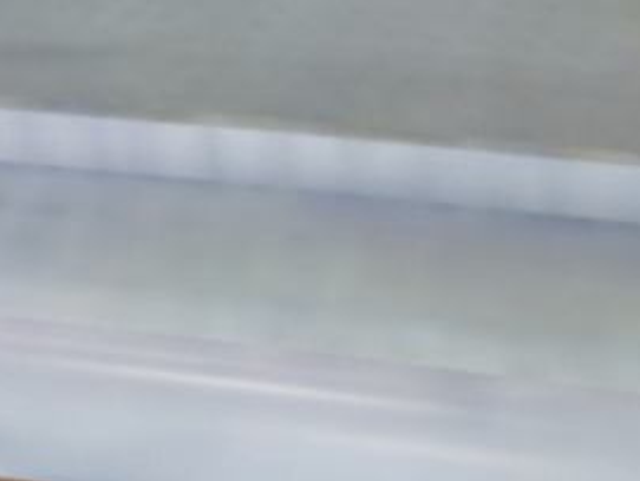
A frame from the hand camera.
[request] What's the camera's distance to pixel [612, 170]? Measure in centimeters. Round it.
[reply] 12cm
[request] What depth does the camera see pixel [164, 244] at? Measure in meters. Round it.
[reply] 0.12m
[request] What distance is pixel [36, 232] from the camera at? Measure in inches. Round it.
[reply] 5in
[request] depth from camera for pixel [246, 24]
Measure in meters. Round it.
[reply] 0.21m
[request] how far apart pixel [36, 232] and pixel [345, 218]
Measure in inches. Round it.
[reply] 1in
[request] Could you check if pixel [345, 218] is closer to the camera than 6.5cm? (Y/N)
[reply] N
